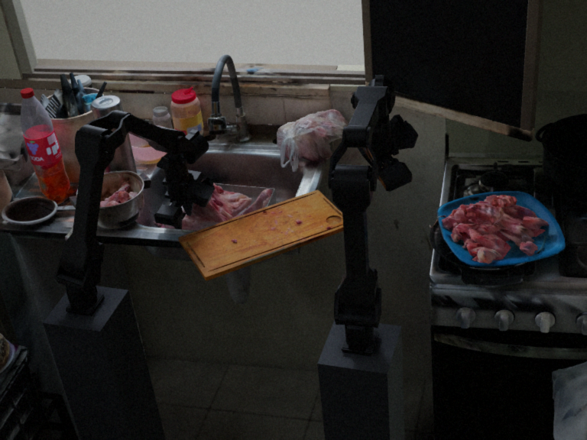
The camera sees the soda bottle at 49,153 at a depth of 7.5 ft.
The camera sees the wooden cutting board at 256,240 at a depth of 6.9 ft.
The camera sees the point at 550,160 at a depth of 6.8 ft.
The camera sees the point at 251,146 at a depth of 8.2 ft.
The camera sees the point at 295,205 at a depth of 7.3 ft.
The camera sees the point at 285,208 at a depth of 7.2 ft.
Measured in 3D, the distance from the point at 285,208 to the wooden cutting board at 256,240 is 0.5 ft.
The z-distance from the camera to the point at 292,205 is 7.3 ft.
